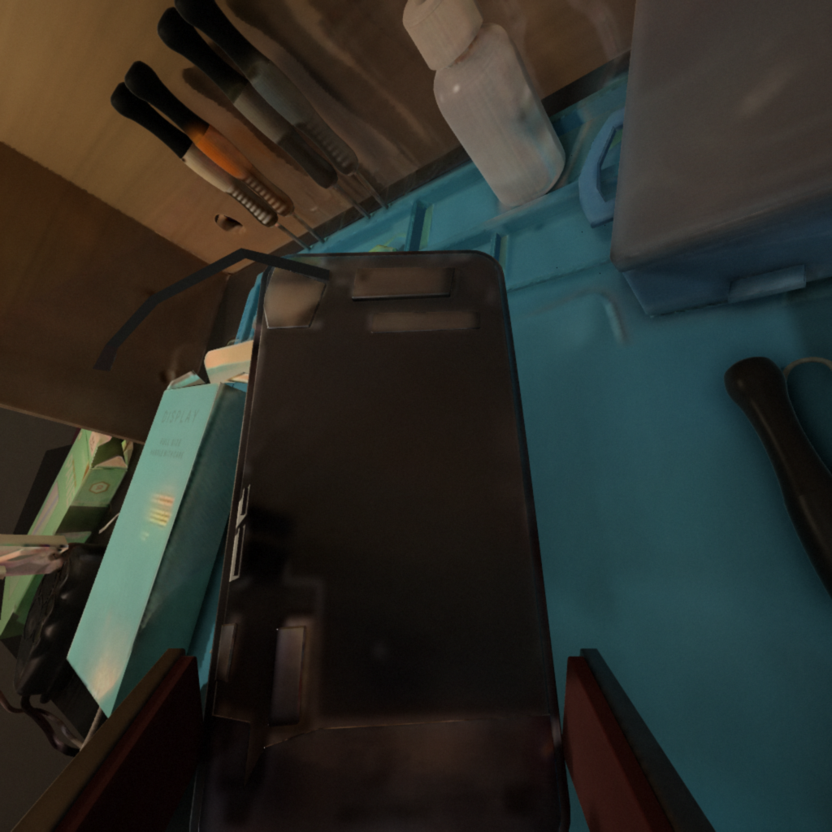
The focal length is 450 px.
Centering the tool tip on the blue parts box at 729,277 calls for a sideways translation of 10.4 centimeters to the right.
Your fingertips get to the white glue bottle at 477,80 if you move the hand 3.0 centimeters to the right, 17.1 centimeters up and 11.0 centimeters forward.
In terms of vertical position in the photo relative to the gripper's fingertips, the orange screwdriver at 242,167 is further up.
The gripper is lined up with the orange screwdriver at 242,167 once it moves 9.9 centimeters to the left and 17.5 centimeters up.
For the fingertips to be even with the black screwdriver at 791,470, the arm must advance 2.8 centimeters.
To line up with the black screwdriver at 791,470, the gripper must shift right.
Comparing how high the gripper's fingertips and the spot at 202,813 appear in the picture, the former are higher.
